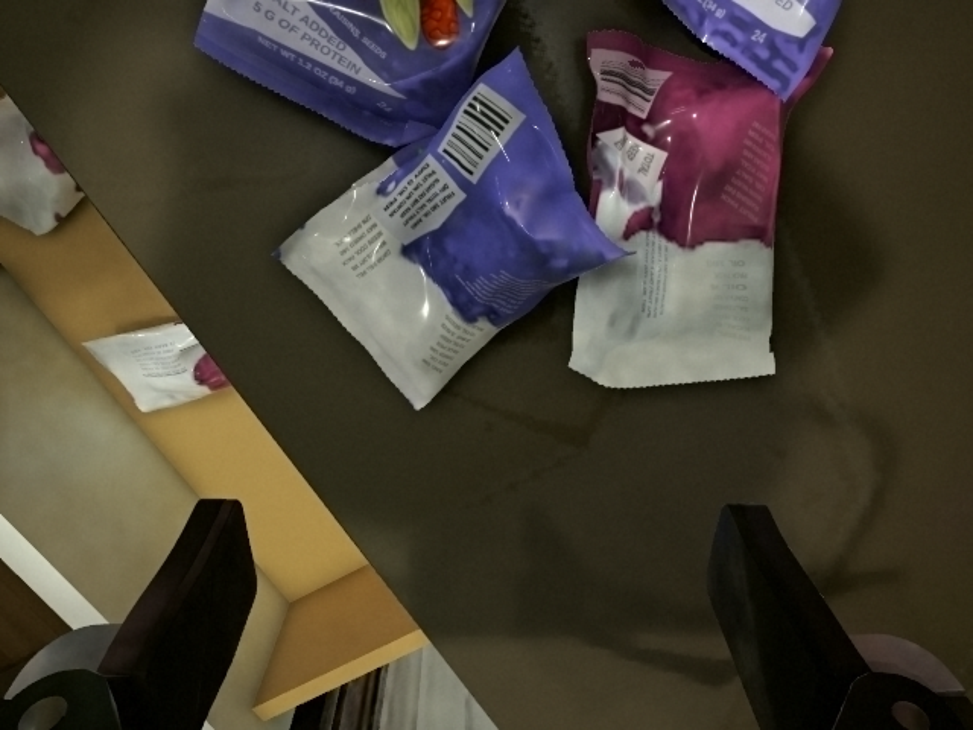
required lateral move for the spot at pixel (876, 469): right
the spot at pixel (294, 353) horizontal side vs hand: left
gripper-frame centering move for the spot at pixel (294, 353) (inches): 2.8 to the left, 1.0 down
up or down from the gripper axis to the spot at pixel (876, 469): down
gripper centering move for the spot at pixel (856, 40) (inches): 4.7 to the right, 3.2 up
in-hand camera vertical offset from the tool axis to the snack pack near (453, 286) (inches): 0.3 up
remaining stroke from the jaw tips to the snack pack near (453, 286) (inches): 4.1
